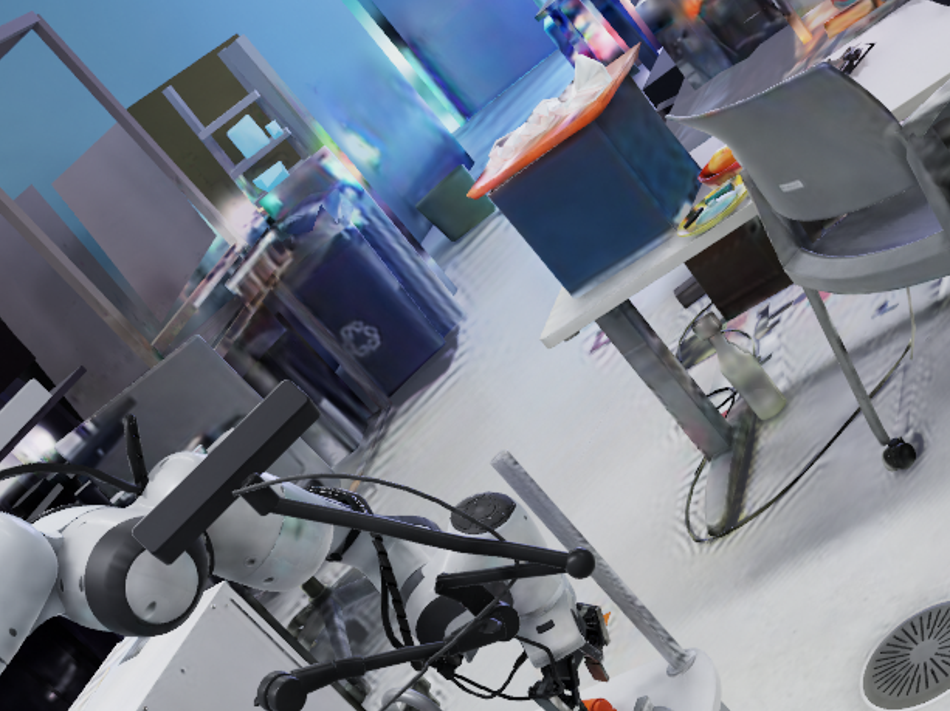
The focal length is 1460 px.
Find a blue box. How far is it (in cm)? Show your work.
Position in the image: (622, 155)
Edges: (534, 251), (675, 134)
Size in the image = sqrt((675 - 534)^2 + (251 - 134)^2) = 183 px
Physical size: about 37.1 cm
Depth = focal length * physical size / size in the image = 1460 * 37.1 / 183 = 296.0 cm
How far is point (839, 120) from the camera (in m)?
2.158
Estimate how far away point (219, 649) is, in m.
1.919
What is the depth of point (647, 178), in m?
2.742
